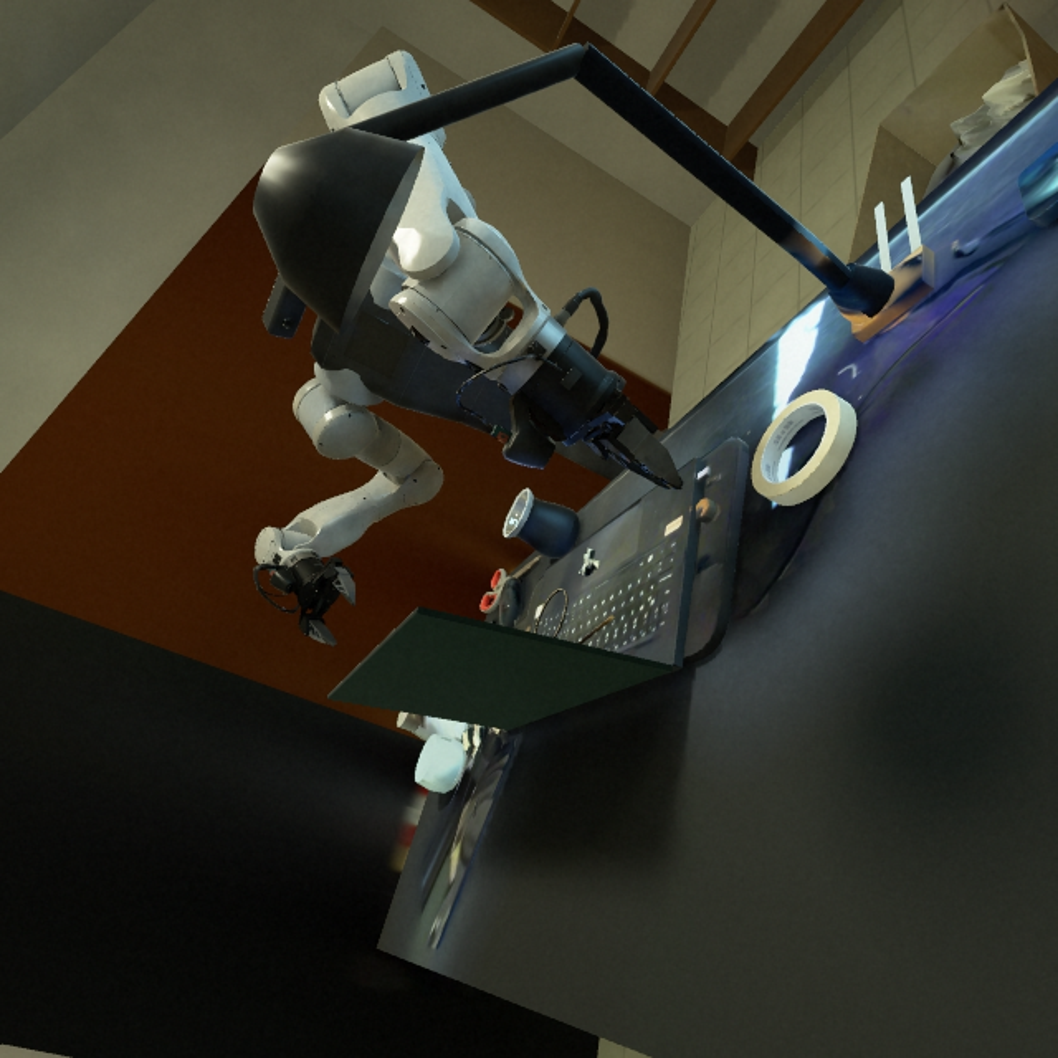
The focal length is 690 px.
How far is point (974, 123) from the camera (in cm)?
138.2
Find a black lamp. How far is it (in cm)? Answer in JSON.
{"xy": [329, 263], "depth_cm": 36.8}
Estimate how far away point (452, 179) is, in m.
0.597
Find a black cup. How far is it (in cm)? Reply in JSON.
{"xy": [548, 519], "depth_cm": 102.9}
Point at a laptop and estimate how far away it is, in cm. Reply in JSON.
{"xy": [652, 571], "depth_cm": 72.6}
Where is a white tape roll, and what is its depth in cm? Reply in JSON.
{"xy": [825, 467], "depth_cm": 56.0}
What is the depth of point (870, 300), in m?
0.576
